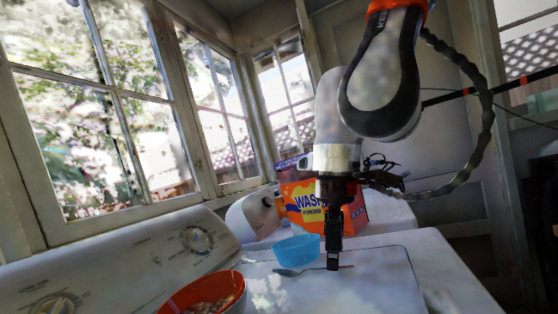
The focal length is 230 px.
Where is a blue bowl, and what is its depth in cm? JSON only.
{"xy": [301, 253], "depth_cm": 48.2}
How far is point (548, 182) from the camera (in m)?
1.11
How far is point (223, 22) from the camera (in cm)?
149.7
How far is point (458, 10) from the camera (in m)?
1.20
